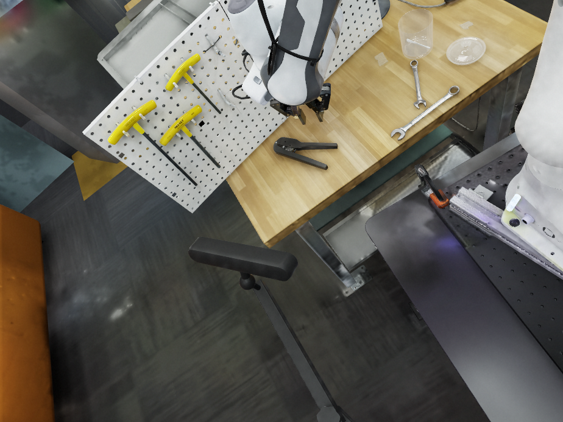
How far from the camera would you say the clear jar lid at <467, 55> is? 999 mm
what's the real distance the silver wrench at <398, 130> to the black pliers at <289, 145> 298 mm
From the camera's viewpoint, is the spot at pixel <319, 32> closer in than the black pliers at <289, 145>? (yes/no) yes
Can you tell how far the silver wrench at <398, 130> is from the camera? 992 mm
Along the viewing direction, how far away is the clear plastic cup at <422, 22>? 1049 mm
